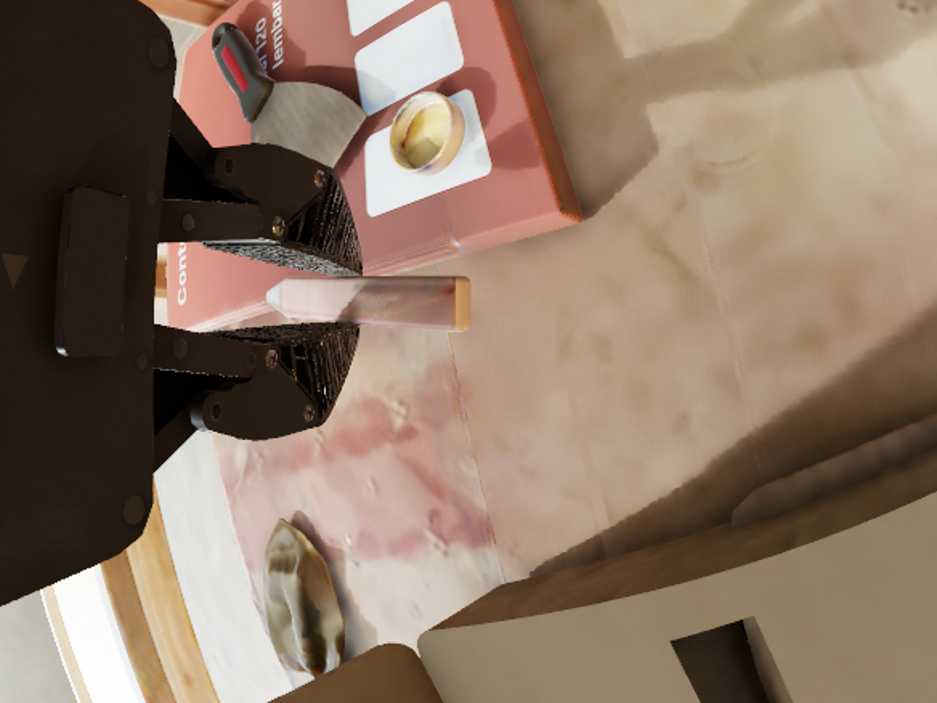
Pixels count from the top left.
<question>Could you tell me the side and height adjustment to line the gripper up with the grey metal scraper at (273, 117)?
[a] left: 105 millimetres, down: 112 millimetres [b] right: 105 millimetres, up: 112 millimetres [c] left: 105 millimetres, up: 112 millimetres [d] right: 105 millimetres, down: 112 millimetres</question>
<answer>[c] left: 105 millimetres, up: 112 millimetres</answer>
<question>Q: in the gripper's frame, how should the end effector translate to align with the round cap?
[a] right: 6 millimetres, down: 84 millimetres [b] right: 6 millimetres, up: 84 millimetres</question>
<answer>[b] right: 6 millimetres, up: 84 millimetres</answer>
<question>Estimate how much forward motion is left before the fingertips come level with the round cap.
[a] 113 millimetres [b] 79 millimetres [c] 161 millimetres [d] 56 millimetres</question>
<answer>[d] 56 millimetres</answer>
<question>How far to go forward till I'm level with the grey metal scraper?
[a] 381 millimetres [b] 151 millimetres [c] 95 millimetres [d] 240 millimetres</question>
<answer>[c] 95 millimetres</answer>
